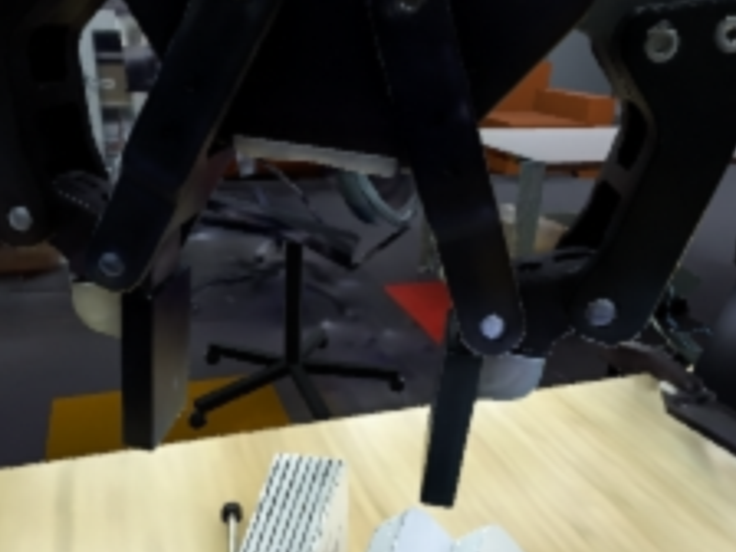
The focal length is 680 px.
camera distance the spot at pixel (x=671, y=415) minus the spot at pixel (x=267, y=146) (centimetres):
31.4
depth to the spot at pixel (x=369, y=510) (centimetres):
33.4
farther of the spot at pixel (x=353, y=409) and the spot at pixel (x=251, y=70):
spot at pixel (x=353, y=409)
